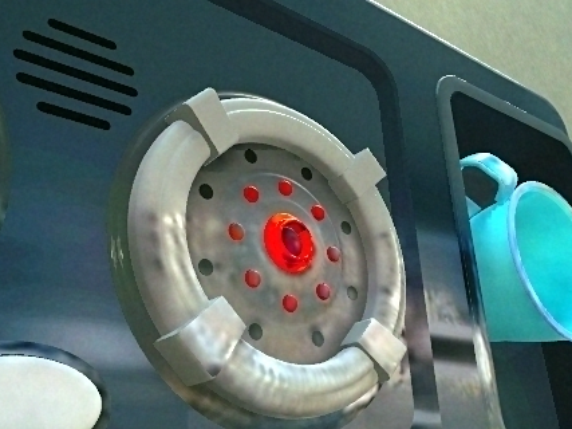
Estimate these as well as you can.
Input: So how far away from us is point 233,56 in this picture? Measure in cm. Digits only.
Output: 16.8
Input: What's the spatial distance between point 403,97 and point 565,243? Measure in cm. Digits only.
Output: 9.6
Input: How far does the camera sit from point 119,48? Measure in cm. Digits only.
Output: 14.4
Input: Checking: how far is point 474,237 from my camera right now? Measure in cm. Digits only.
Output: 22.2
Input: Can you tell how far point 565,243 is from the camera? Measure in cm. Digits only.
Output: 24.6
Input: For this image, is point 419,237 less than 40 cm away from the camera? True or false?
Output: True.
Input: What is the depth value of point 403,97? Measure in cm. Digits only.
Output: 21.2
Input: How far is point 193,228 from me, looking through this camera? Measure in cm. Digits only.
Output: 13.8
